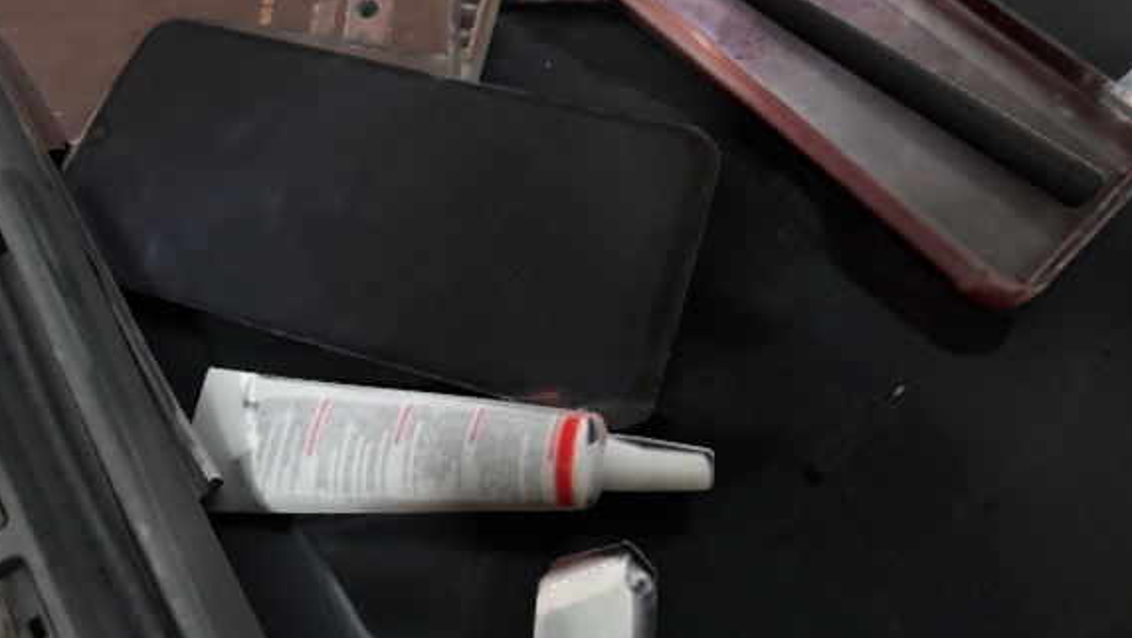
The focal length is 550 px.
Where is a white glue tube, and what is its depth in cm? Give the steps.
Pixel: (285, 434)
Edges: (393, 512), (402, 390)
Span in pixels = sqrt((402 - 393)^2 + (512 - 390)^2) = 122 px
True span: about 2.4 cm
Depth = focal length * true span / span in pixels = 550 * 2.4 / 122 = 10.8 cm
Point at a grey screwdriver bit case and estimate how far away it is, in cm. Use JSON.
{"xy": [125, 510], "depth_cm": 9.6}
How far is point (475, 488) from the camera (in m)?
0.107
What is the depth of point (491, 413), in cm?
11.2
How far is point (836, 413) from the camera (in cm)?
12.6
